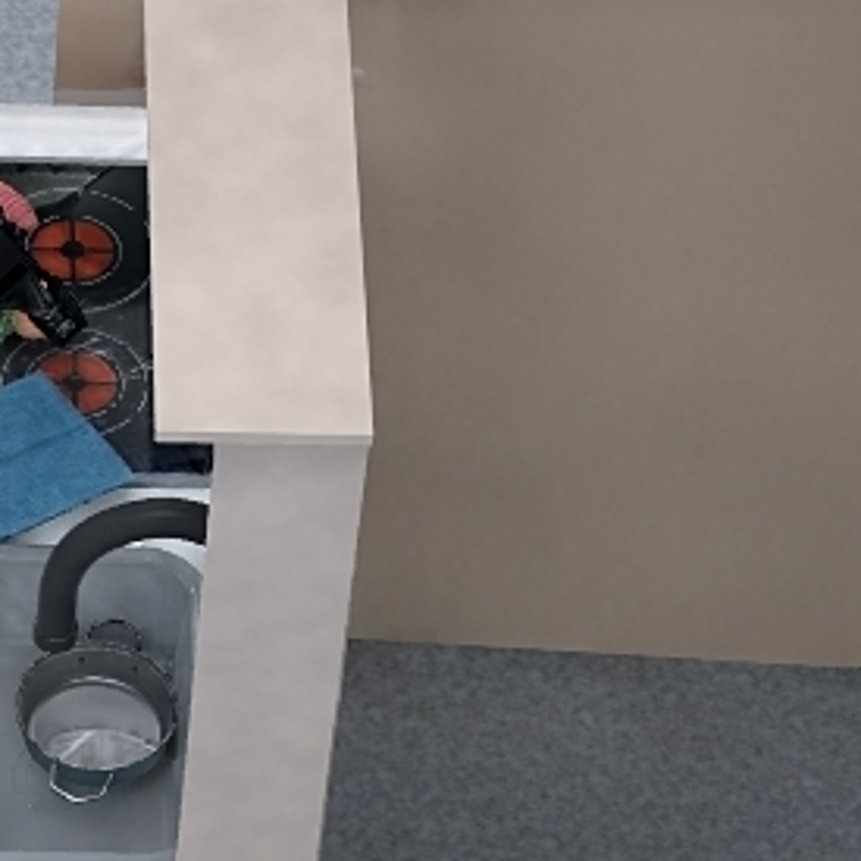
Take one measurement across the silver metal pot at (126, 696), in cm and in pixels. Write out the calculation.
Actual size ≈ 10.1 cm
Edge pixels: (29, 754), (164, 670)
Apparent size = √((164 - 29)² + (754 - 670)²) = 159 px
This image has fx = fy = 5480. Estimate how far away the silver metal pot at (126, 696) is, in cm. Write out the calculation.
Distance from the camera = focal length × actual size / apparent size = 5480 × 10.1 / 159 = 348.1 cm
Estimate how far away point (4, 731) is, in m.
3.33
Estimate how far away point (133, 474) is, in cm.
336.9
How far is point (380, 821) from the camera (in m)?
4.07
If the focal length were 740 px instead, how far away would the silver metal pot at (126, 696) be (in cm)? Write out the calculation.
Distance from the camera = focal length × actual size / apparent size = 740 × 10.1 / 159 = 47.0 cm
